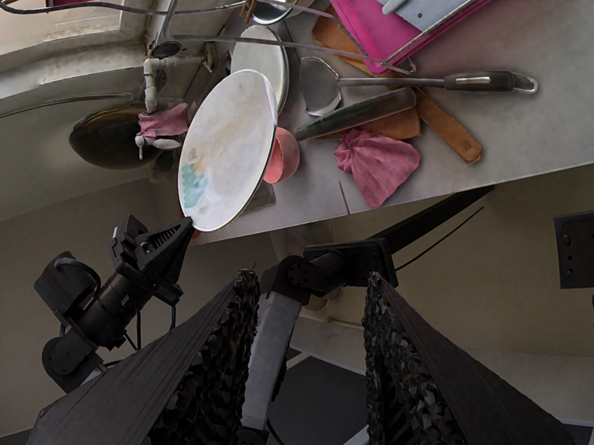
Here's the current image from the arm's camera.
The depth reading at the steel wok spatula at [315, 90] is 0.469 m.
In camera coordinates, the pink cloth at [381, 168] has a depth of 0.409 m.
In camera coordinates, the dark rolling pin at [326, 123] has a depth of 0.431 m.
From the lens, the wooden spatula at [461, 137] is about 0.306 m away.
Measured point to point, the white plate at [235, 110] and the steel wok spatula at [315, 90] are 0.163 m apart.
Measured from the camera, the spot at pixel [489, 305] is 1.059 m away.
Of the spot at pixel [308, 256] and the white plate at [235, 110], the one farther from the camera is the spot at pixel [308, 256].
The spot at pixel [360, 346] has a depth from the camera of 1.581 m.
